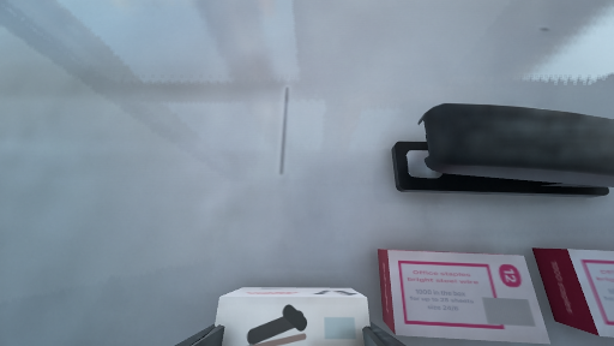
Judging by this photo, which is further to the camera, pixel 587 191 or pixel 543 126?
pixel 587 191

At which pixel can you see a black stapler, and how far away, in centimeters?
(537,155), 8.1 centimeters

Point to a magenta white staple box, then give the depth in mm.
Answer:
(488, 298), 90 mm

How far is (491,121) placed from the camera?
0.277 feet

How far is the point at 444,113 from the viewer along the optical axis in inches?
3.42

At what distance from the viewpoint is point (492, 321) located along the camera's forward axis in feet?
0.287

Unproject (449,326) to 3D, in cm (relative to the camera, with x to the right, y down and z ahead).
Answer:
(6.4, 6.9, 8.7)

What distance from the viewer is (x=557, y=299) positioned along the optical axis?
99mm

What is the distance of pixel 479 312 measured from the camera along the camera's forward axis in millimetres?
89

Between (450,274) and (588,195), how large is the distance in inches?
4.09

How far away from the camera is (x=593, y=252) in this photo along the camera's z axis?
0.312 feet

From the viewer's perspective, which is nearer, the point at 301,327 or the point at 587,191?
the point at 301,327

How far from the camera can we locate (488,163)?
3.17 inches

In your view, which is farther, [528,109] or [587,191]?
[587,191]

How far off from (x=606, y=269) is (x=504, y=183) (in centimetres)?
5.3

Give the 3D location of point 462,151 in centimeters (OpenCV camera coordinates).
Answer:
(6.4, -0.9, 8.0)

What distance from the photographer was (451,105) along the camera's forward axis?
8.8 cm

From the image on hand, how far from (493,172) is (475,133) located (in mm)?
21
